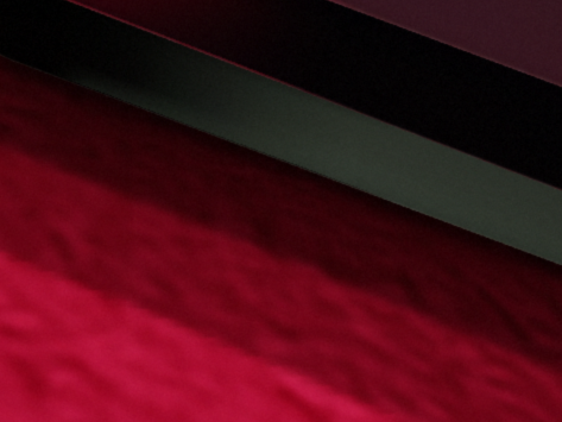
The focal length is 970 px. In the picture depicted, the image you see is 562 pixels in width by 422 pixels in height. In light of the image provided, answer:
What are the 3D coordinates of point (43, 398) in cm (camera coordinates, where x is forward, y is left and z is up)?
(14.7, 3.5, -2.8)

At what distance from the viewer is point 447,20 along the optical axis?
5.77 inches

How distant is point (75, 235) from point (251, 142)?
0.05m

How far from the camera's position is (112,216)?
0.615 feet

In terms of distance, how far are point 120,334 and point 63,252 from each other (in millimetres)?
22

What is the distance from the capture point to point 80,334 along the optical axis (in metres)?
0.16

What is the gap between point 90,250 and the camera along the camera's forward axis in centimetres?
17.8

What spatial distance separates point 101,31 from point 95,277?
0.07 m

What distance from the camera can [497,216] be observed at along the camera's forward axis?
0.21 meters

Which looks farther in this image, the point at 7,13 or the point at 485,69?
the point at 7,13

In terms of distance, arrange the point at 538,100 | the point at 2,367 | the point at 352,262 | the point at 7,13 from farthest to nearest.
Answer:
the point at 7,13
the point at 352,262
the point at 538,100
the point at 2,367

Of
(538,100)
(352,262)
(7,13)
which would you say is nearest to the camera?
(538,100)

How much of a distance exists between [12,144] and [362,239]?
74 mm

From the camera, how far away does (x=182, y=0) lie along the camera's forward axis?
186mm

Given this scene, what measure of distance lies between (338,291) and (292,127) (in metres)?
0.04

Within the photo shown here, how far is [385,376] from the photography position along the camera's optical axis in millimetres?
169

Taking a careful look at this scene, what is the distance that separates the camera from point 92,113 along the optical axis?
216mm

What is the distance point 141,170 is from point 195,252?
2.7 cm

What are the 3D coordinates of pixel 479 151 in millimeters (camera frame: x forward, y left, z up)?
(182, -38, 11)

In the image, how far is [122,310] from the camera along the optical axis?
167 millimetres

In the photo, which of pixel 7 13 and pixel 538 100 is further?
pixel 7 13

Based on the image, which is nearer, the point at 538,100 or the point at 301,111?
the point at 538,100

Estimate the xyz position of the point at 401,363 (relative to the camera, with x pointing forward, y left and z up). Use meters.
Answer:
(0.173, -0.021, -0.027)
